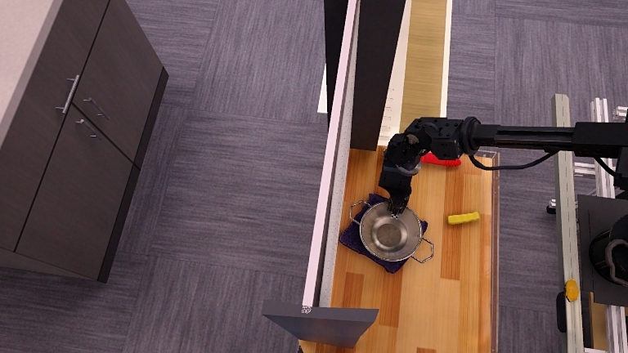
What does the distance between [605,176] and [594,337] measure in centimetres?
59.2

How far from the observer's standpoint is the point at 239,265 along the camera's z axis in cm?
138.7

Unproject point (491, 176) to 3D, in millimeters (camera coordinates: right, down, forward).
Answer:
(308, 1, 822)

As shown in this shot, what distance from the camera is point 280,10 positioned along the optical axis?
1.72 metres

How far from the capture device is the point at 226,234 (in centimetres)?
142.3

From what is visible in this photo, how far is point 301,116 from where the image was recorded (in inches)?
61.41

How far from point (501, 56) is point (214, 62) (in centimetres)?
98.7

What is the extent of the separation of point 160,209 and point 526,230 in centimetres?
110.1

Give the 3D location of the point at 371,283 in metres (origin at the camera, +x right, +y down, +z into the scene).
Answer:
(0.093, 0.174, 0.764)

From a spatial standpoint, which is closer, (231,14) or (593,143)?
(593,143)

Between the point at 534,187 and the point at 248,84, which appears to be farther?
the point at 248,84

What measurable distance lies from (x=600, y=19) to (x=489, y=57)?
42.9 centimetres

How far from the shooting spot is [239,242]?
141.3 centimetres

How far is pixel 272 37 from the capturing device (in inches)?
66.15

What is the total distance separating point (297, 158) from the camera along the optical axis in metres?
1.50

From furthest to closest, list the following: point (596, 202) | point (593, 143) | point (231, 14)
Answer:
point (231, 14), point (596, 202), point (593, 143)

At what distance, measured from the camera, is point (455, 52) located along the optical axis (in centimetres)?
162.6
